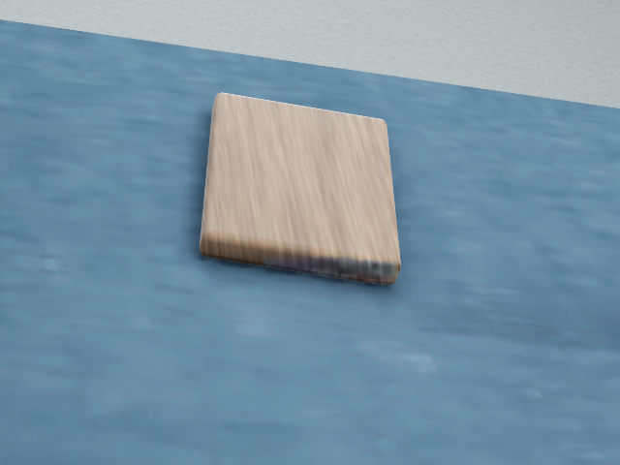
> Quick one: depth of the wooden board at pixel (306, 167)? No need to be exact.
54 cm
> Can you tell if the spot at pixel (240, 137) is closer to the camera than the spot at pixel (34, 229)? (yes/no)
No
> Work out how much farther the spot at pixel (603, 308) lies from the camera than the spot at pixel (114, 324) does. No need to be exact.
9 cm
> quick check: the spot at pixel (418, 263) or the spot at pixel (501, 101) closer to cam?
The spot at pixel (418, 263)
> From where this photo was taken, how far away is the spot at pixel (573, 204)? No need to be exact.
60 cm
